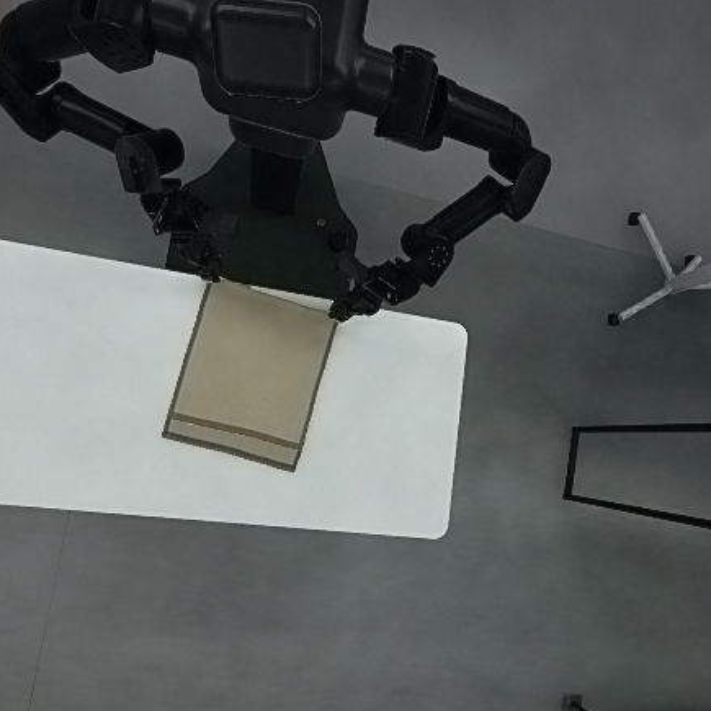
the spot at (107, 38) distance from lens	2.9 feet.
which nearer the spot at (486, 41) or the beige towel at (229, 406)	The beige towel at (229, 406).
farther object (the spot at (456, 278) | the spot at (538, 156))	The spot at (456, 278).
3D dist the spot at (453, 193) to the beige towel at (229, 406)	5.1 feet.
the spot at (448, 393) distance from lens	4.8 feet.
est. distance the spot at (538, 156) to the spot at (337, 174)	4.5 feet.
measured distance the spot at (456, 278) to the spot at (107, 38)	5.6 feet.
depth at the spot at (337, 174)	7.7 feet.
